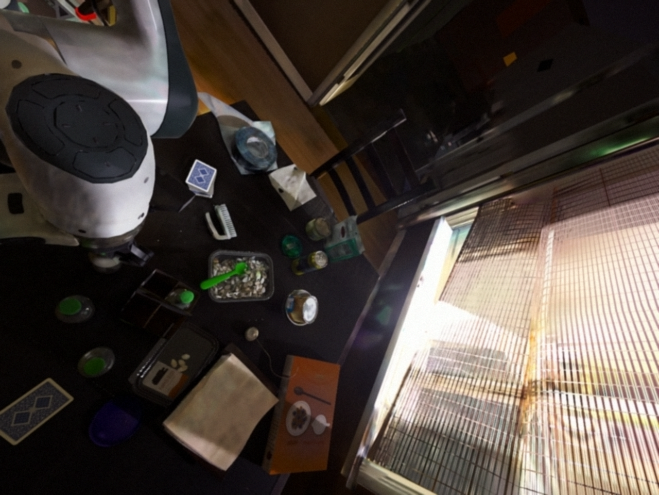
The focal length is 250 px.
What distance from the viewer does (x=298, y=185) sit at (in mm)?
1000

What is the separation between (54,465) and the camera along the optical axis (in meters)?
0.460

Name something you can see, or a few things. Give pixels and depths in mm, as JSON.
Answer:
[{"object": "blue lid", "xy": [109, 419], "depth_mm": 513}, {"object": "chair", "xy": [404, 159], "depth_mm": 1219}, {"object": "bottle carrier", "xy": [148, 306], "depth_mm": 603}, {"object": "single playing card", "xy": [28, 417], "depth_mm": 452}]

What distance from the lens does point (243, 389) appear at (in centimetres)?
61.5

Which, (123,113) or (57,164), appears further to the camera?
(123,113)

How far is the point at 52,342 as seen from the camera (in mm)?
495

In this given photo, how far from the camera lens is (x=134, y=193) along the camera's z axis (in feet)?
0.672

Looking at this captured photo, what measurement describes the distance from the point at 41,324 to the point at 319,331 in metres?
0.697

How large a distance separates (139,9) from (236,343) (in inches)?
27.64

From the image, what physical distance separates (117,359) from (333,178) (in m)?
1.213

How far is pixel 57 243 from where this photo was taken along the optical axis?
0.866 feet

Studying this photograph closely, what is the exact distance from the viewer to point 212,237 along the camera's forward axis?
74.4 cm

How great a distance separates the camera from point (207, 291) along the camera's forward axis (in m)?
0.698

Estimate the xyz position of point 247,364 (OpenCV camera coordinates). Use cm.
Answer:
(-22.6, 32.4, 68.3)

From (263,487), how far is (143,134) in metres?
0.876

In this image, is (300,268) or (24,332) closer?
(24,332)

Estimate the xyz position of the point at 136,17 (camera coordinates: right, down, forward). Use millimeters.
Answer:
(-171, -203, 219)

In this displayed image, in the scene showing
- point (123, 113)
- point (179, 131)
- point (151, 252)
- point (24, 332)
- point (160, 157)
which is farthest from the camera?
point (160, 157)
